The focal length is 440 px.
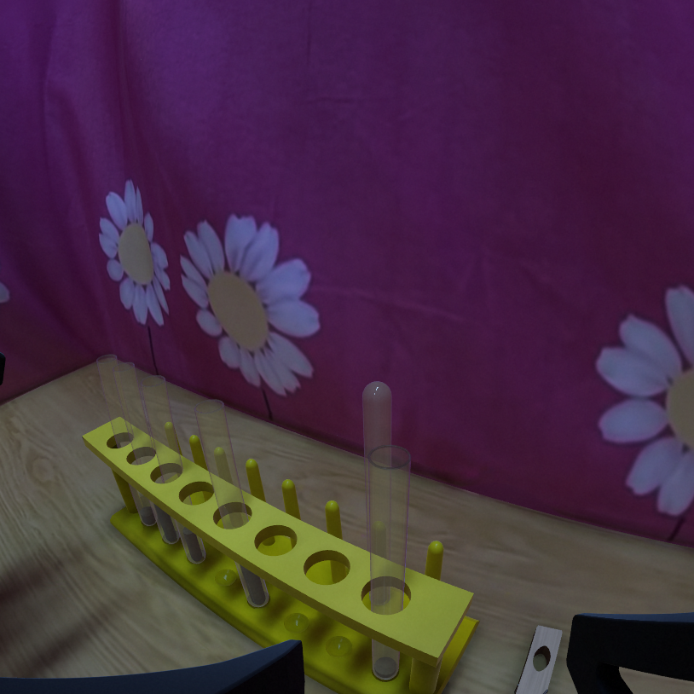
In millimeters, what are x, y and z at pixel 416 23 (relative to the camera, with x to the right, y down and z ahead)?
(46, -233, 251)

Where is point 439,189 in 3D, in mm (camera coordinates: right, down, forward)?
(63, -109, 283)

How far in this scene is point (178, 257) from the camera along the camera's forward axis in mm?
431

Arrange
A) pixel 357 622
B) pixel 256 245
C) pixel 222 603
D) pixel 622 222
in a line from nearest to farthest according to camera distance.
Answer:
pixel 357 622 < pixel 622 222 < pixel 222 603 < pixel 256 245

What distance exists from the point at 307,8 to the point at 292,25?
2.0 centimetres

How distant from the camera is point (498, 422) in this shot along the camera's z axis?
1.106ft

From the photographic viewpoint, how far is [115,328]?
2.071 ft

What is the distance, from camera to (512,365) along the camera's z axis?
311 millimetres

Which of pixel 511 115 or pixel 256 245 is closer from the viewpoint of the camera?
pixel 511 115

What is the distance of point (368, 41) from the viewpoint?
0.27 meters

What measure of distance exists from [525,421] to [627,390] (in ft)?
0.31

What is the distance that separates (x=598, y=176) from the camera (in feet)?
0.71

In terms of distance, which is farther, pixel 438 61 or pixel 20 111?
pixel 20 111

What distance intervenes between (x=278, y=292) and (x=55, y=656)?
33.4 cm

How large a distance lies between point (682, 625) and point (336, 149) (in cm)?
33.6

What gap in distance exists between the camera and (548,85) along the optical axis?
0.701ft

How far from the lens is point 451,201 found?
281 mm
